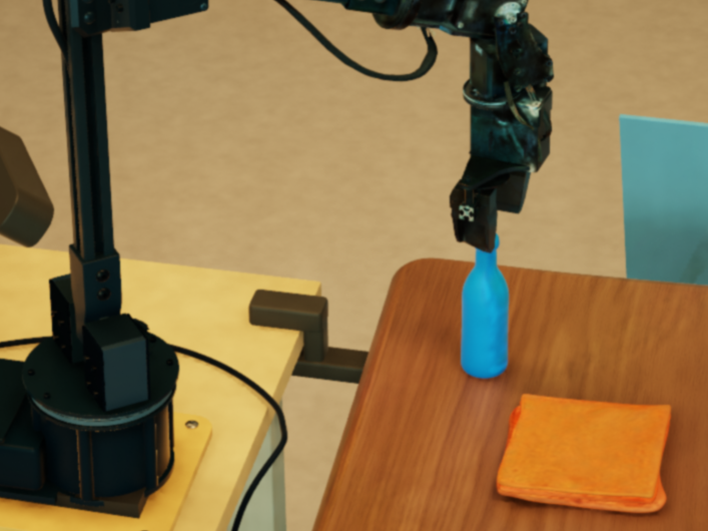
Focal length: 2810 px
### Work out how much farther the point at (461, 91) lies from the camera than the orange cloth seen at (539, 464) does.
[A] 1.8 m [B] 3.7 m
A

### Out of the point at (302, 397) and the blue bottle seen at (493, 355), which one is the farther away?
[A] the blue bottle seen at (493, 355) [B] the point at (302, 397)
B

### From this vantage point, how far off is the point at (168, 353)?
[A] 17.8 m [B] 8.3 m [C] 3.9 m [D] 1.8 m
D

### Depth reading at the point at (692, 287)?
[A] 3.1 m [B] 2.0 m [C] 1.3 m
B

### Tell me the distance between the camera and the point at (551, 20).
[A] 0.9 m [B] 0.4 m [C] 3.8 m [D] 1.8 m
C

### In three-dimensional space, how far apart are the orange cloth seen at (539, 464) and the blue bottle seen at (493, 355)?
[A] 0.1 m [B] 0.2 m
A

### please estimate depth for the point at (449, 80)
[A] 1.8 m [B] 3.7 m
B

